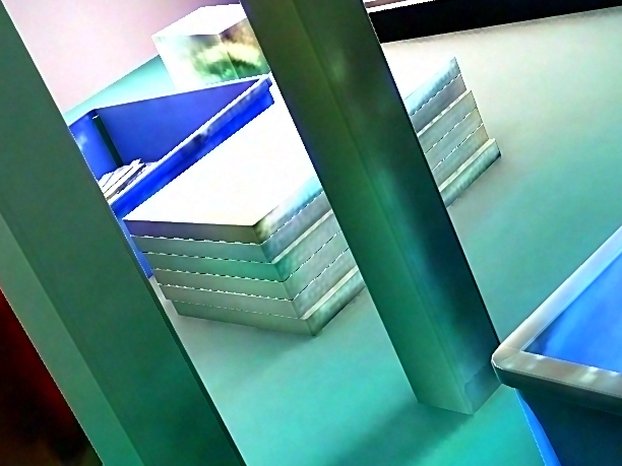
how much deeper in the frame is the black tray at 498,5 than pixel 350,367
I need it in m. 0.460
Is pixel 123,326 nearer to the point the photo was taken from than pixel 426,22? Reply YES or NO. YES
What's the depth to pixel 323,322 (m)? 0.732
